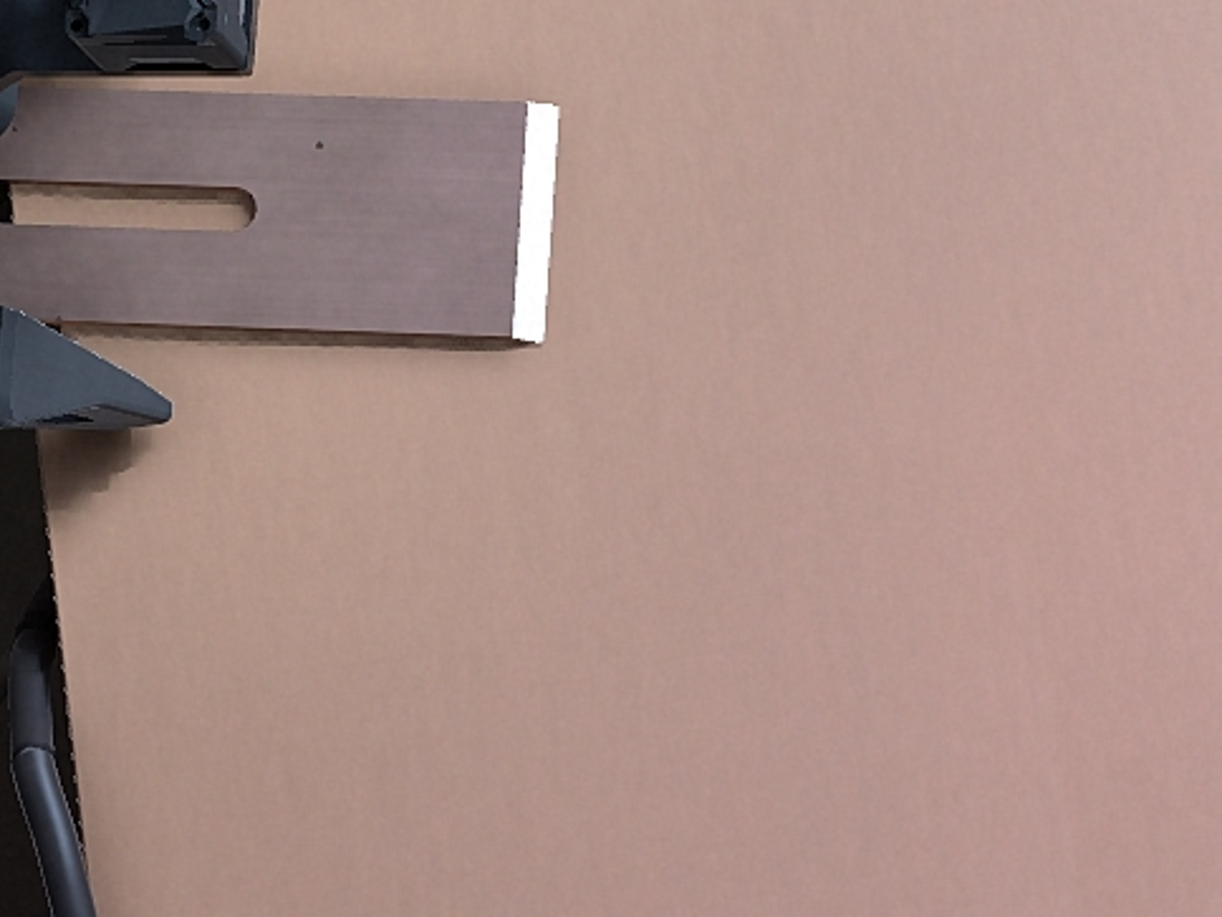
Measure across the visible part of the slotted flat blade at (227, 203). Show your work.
Physical size ≈ 4.3 cm
Edges: (223, 330), (231, 93)
Size in pixels = √((231 - 223)² + (330 - 93)²) = 237 px
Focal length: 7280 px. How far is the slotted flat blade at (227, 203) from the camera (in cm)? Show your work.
Depth = focal length · physical size / size in pixels = 7280 · 4.3 / 237 = 132.1 cm
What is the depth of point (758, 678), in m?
1.25
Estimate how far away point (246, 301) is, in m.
1.28
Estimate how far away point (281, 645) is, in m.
1.26
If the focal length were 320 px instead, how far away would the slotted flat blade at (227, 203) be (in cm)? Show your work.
Depth = focal length · physical size / size in pixels = 320 · 4.3 / 237 = 5.8 cm
